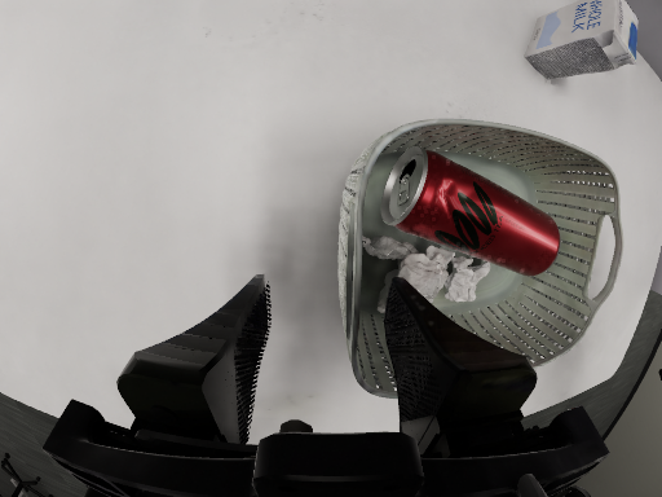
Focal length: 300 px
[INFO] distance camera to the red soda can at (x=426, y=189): 160 millimeters
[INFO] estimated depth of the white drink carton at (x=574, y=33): 139 millimeters
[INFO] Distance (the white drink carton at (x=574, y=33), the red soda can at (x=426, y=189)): 202 millimeters
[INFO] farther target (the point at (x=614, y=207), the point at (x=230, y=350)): The point at (x=614, y=207)
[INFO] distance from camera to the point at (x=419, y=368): 78 millimeters
